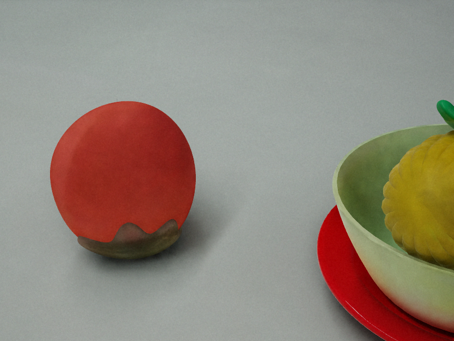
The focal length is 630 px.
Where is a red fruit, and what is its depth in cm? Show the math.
Pixel: (144, 178)
Endpoints: (122, 101), (122, 259)
Size in the image = 259 - 101 = 158 px
Actual size ≈ 5.5 cm
Depth = focal length * actual size / size in the image = 630 * 5.5 / 158 = 21.9 cm
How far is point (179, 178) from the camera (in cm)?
21.9
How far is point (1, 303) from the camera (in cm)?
21.8
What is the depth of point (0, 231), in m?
0.254
